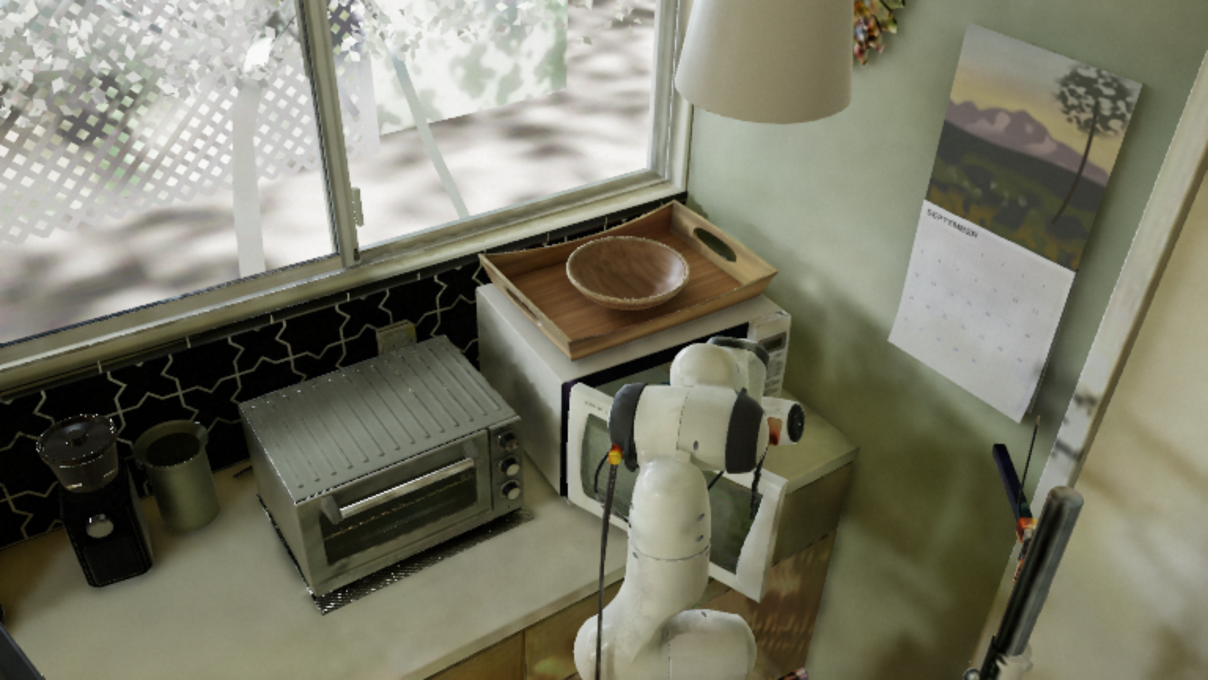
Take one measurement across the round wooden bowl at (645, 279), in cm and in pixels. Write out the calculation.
Real size ≈ 24.9 cm
Endpoints: (566, 273), (690, 273)
Apparent size = 690 - 566 = 124 px
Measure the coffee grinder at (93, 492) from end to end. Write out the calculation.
Real size ≈ 30.5 cm
Endpoints: (69, 417), (123, 580)
Apparent size = √((123 - 69)² + (580 - 417)²) = 172 px
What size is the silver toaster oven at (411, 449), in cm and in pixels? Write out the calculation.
Real size ≈ 49.2 cm
Endpoints: (267, 515), (509, 405)
Apparent size = √((509 - 267)² + (515 - 405)²) = 266 px
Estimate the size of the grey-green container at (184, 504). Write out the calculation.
Real size ≈ 21.2 cm
Endpoints: (161, 423), (207, 525)
Apparent size = √((207 - 161)² + (525 - 423)²) = 112 px
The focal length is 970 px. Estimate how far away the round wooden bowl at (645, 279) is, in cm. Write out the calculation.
Depth = focal length × real size / apparent size = 970 × 24.9 / 124 = 194.8 cm
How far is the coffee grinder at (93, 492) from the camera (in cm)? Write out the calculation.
Depth = focal length × real size / apparent size = 970 × 30.5 / 172 = 172.0 cm
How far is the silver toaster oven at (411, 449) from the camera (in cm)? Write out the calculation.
Depth = focal length × real size / apparent size = 970 × 49.2 / 266 = 179.4 cm
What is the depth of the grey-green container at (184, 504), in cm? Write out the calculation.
Depth = focal length × real size / apparent size = 970 × 21.2 / 112 = 183.6 cm
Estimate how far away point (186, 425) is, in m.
1.835
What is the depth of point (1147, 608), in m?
1.634
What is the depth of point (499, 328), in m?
1.962
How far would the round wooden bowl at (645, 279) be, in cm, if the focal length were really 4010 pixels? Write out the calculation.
Depth = focal length × real size / apparent size = 4010 × 24.9 / 124 = 805.2 cm
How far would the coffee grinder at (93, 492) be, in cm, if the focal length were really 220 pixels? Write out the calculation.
Depth = focal length × real size / apparent size = 220 × 30.5 / 172 = 39.0 cm
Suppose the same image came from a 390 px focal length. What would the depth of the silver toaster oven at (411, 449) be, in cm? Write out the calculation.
Depth = focal length × real size / apparent size = 390 × 49.2 / 266 = 72.1 cm
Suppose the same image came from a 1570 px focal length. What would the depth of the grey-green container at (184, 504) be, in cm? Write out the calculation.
Depth = focal length × real size / apparent size = 1570 × 21.2 / 112 = 297.2 cm
